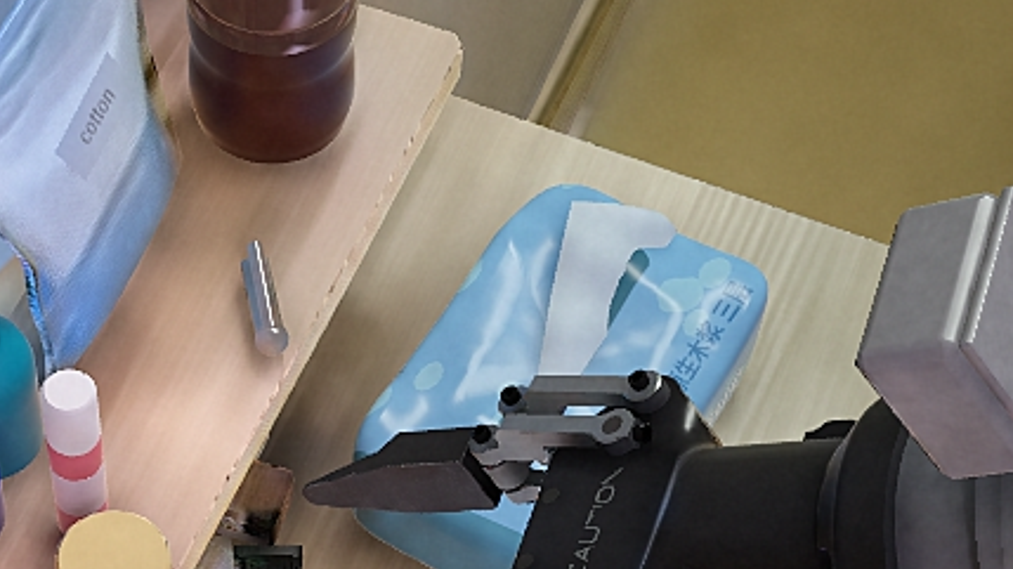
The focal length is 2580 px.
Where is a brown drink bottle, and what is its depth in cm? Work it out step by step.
Location: (244, 74)
Opposite edges: (189, 28), (355, 28)
Span in pixels = 355 - 189 = 166 px
True span ≈ 5.3 cm
Depth = focal length × true span / span in pixels = 2580 × 5.3 / 166 = 82.4 cm
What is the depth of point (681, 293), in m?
0.90
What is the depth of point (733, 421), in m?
0.94
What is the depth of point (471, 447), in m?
0.68
